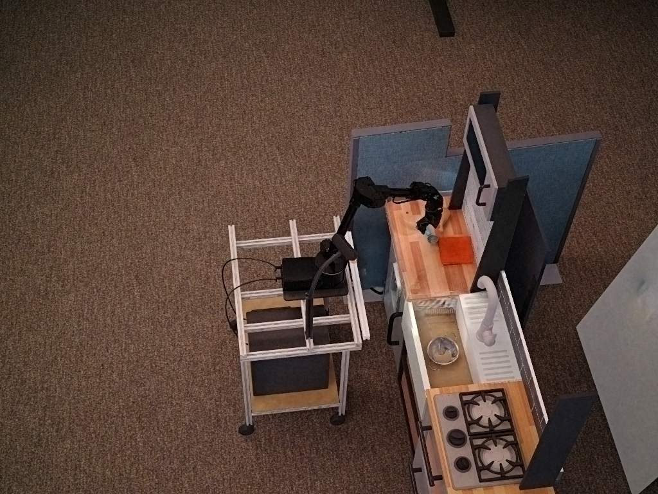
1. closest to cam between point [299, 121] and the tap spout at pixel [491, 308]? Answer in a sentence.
Between point [299, 121] and the tap spout at pixel [491, 308], the lens is nearest to the tap spout at pixel [491, 308].
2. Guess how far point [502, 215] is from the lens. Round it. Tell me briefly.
Point [502, 215] appears at a camera distance of 2.8 meters.
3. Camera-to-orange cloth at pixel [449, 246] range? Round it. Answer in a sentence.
The orange cloth at pixel [449, 246] has a depth from the camera of 3.2 meters.
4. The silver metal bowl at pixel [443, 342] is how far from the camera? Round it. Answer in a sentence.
Looking through the camera, the silver metal bowl at pixel [443, 342] is about 3.0 meters away.
